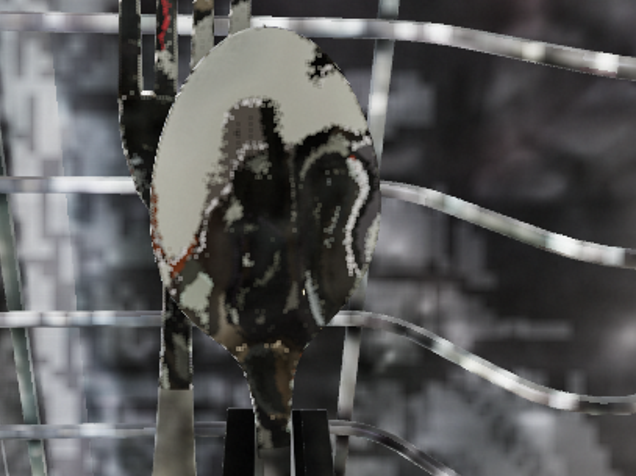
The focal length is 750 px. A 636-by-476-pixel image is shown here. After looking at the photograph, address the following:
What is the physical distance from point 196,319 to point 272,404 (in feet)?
0.065

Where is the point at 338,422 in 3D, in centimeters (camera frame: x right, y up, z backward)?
(0.5, -4.3, -17.4)

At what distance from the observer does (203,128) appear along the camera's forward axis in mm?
109

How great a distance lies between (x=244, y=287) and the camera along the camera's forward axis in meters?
0.125

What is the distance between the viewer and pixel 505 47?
0.415ft

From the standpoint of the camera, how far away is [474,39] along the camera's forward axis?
130mm

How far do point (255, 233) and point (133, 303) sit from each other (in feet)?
0.276

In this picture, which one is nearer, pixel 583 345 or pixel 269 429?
pixel 269 429

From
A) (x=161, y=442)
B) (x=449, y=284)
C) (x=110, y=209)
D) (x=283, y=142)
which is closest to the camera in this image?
(x=283, y=142)

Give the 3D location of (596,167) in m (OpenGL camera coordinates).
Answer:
(0.069, 0.017, -0.196)

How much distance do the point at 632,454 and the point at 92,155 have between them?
0.187 metres

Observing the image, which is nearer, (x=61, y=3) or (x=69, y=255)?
(x=61, y=3)

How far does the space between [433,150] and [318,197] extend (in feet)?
0.247

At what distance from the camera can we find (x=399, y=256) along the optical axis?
0.656 ft

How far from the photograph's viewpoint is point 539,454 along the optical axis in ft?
0.777

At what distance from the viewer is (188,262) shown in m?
0.119

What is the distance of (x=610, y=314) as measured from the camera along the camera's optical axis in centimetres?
21.7
